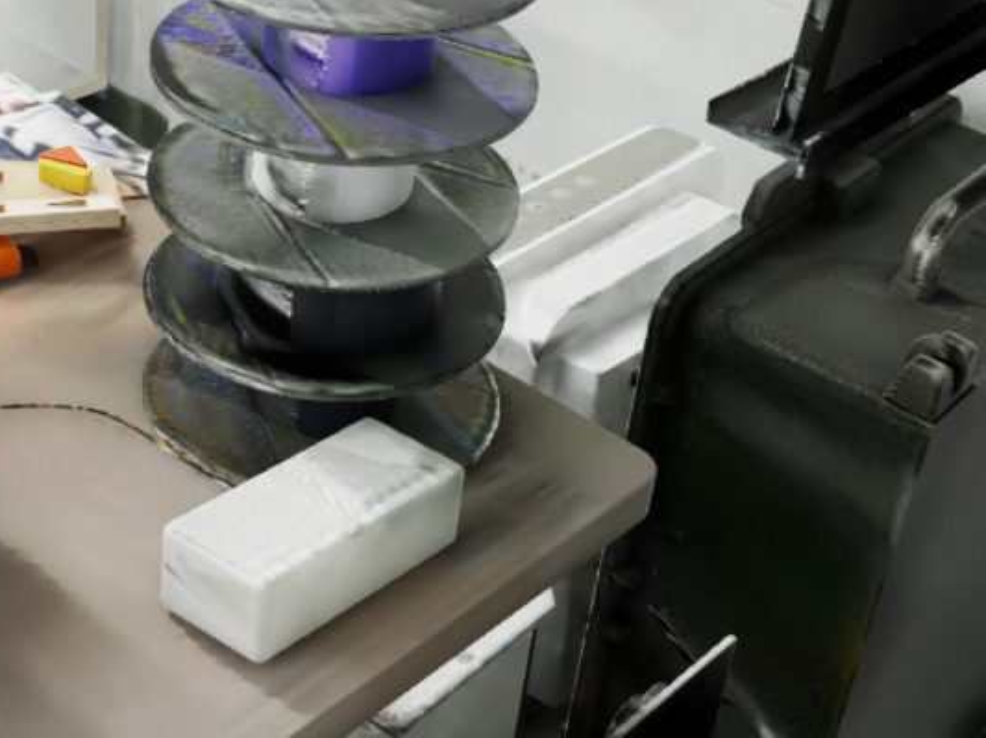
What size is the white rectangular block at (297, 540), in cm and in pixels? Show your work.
Real size ≈ 15.7 cm
Opposite edges: (180, 615), (436, 453)
Apparent size = √((436 - 180)² + (615 - 453)²) = 303 px
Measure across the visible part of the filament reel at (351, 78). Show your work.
Real size ≈ 20.0 cm
Opposite edges: (155, 78), (537, 78)
Apparent size = 537 - 155 = 382 px
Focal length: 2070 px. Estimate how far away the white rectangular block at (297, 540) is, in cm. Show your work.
Depth = focal length · real size / apparent size = 2070 · 15.7 / 303 = 107.3 cm
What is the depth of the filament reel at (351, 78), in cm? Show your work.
Depth = focal length · real size / apparent size = 2070 · 20.0 / 382 = 108.4 cm
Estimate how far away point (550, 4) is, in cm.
236.7
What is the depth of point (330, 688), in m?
0.998
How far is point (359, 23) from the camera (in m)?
0.968
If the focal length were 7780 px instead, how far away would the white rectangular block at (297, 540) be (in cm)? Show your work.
Depth = focal length · real size / apparent size = 7780 · 15.7 / 303 = 403.1 cm
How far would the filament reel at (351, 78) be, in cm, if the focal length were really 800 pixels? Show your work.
Depth = focal length · real size / apparent size = 800 · 20.0 / 382 = 41.9 cm
